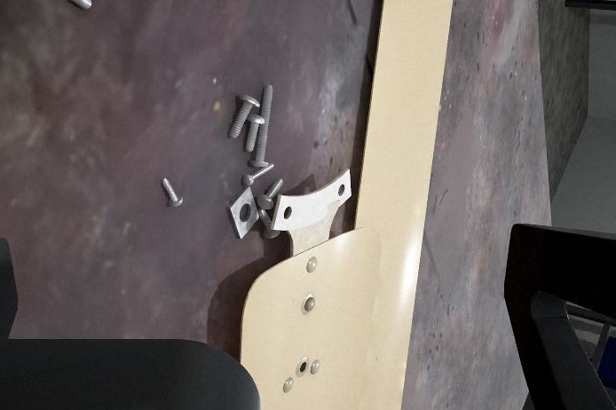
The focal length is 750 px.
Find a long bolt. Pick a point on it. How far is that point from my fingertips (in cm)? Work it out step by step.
Where the fingertips would meet: at (258, 264), depth: about 13.5 cm
Long bolt: at (269, 90), depth: about 37.2 cm
Ahead = object depth - fingertip depth = 37.2 - 13.5 = 23.7 cm
Right of the fingertips: about -0.6 cm
Down from the fingertips: about -7.0 cm
Distance = sqrt(ahead^2 + right^2 + down^2) = sqrt(23.7^2 + (-0.6)^2 + (-7.0)^2) = 24.7 cm
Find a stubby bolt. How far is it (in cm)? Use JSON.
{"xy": [254, 130], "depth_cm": 36.6}
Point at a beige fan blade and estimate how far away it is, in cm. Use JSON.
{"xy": [323, 293], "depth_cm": 43.0}
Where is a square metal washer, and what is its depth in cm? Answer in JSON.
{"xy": [244, 196], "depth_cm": 37.6}
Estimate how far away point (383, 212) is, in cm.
52.1
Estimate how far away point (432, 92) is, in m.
0.545
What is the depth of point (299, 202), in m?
0.384
